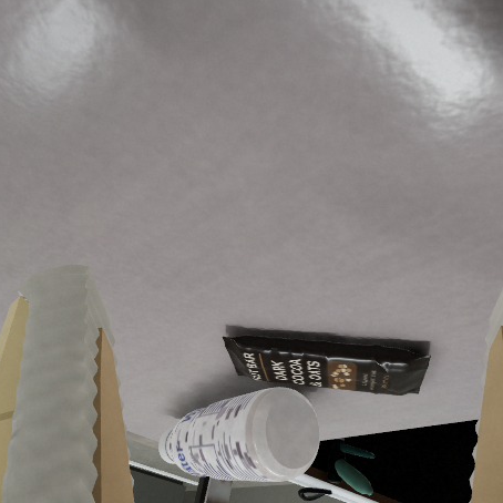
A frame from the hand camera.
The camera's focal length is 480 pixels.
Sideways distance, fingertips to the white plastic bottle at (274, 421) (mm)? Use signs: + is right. -15
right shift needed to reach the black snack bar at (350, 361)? Yes
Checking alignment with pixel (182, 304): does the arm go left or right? left
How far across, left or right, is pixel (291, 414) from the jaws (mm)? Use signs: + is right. -2
